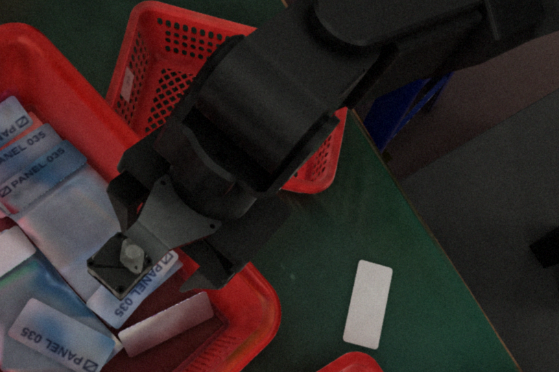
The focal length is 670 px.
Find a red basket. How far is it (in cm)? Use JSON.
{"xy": [151, 10], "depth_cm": 64.1}
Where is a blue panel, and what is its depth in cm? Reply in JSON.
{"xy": [49, 174], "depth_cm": 61.9}
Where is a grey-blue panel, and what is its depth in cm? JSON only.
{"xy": [0, 169], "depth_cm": 62.3}
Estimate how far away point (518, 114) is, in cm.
134.2
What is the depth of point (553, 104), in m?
1.364
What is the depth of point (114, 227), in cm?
60.0
